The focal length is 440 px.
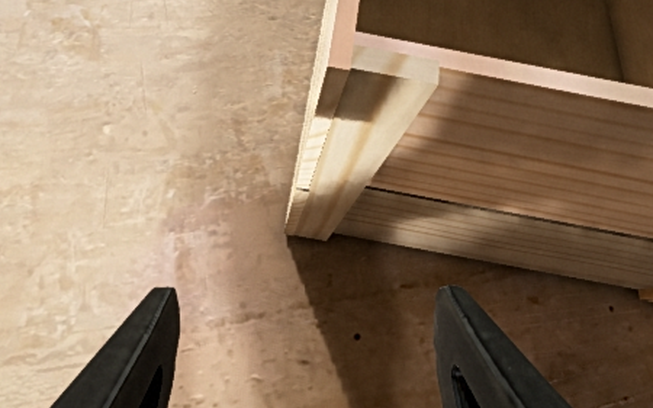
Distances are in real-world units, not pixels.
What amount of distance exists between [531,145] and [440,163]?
3.7 cm

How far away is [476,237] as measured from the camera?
0.288m

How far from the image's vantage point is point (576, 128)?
14.2 centimetres

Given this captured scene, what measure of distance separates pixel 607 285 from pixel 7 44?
1.698 ft

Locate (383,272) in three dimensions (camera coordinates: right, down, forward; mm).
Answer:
(39, 42, 338)

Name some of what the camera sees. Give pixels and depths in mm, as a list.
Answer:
- wooden box [645,135]: 141 mm

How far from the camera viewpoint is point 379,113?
0.137m

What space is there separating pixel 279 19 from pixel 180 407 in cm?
30.8

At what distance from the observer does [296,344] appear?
318mm

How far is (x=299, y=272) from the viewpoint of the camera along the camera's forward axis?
1.080 ft

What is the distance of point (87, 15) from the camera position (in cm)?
35.3

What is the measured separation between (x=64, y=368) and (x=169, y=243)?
0.093 metres

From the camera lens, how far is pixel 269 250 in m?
0.329

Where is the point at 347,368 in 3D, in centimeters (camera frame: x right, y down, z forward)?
(1.1, 9.9, 32.0)

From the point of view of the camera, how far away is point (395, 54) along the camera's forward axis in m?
0.117
